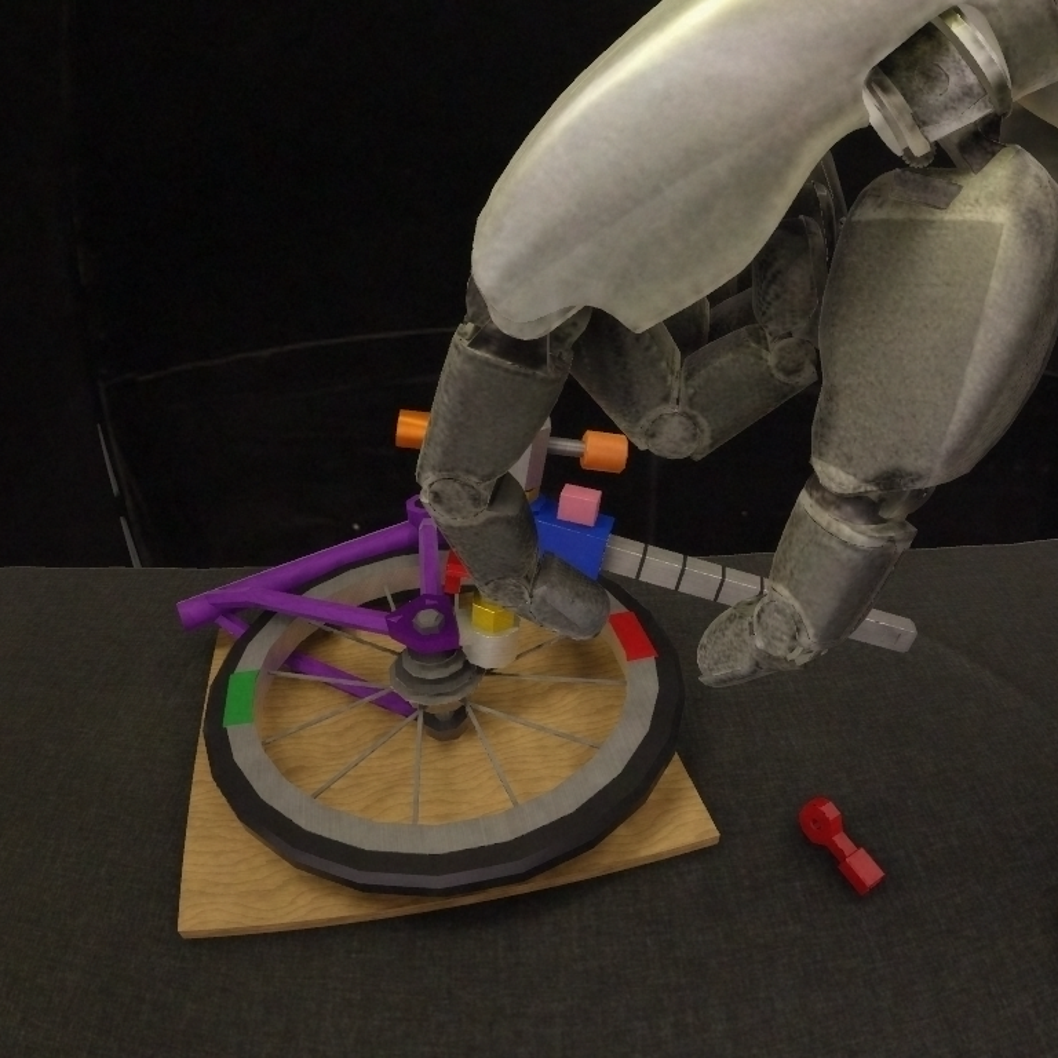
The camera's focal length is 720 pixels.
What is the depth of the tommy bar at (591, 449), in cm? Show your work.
True size ~ 3.7 cm
Endpoints: (548, 444), (628, 454)
Size in the image = sqrt((628 - 548)**2 + (454 - 444)**2) = 81 px
Distance = focal length * true size / size in the image = 720 * 3.7 / 81 = 32.9 cm
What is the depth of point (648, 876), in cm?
33.6
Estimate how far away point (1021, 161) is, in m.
0.086
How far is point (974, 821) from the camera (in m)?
0.357
